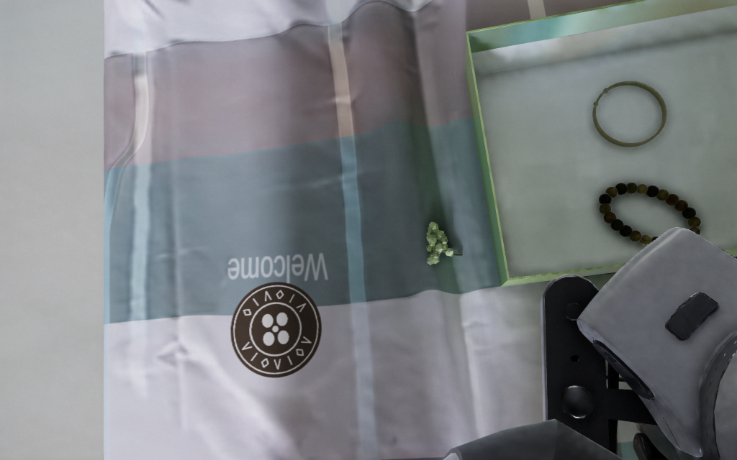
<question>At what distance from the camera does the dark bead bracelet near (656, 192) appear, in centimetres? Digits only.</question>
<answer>45.3</answer>
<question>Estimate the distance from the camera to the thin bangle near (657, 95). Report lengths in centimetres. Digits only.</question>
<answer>47.2</answer>
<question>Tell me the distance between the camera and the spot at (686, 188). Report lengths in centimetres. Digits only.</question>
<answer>45.8</answer>
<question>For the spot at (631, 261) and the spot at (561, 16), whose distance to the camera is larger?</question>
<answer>spot at (561, 16)</answer>
